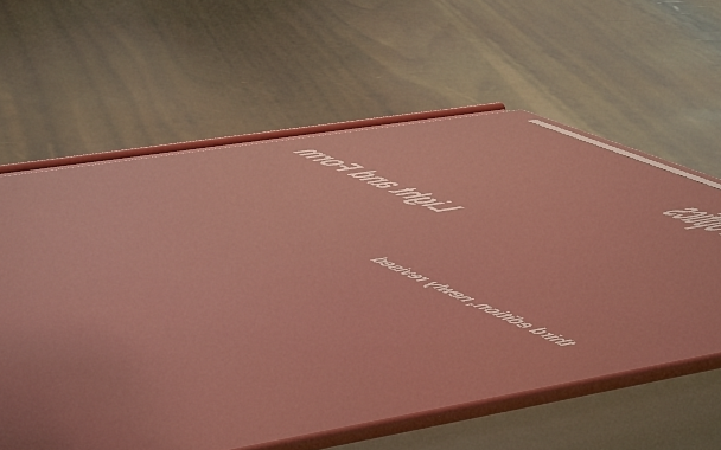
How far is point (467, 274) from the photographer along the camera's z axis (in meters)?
0.499

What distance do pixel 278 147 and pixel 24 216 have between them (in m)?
0.073

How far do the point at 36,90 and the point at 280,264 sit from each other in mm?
291

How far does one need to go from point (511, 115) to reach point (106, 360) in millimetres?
187

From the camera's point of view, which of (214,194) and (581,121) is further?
(581,121)

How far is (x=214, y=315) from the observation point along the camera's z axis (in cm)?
47.1

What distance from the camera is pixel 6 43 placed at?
834 millimetres

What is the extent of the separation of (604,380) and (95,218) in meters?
0.118

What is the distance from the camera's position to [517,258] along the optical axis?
510 mm

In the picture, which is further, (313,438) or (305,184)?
(305,184)

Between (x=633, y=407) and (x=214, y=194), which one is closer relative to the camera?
(x=633, y=407)

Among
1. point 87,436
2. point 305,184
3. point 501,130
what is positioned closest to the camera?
point 87,436

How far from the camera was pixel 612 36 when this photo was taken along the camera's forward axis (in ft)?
2.879

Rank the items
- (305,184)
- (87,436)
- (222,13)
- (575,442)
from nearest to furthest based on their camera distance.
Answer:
(87,436)
(575,442)
(305,184)
(222,13)

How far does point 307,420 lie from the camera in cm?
42.4

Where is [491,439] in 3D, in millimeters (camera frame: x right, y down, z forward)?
(20, 34, 447)

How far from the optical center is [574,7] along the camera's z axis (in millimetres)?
918

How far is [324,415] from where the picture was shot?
427 millimetres

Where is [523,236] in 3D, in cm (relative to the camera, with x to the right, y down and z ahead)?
(3.0, 0.2, 52.4)

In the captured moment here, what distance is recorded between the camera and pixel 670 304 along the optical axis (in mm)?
487

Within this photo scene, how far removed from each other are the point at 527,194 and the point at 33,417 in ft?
0.516

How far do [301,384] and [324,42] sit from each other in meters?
0.421

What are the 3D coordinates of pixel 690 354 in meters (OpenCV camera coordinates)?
(0.053, 0.021, 0.461)
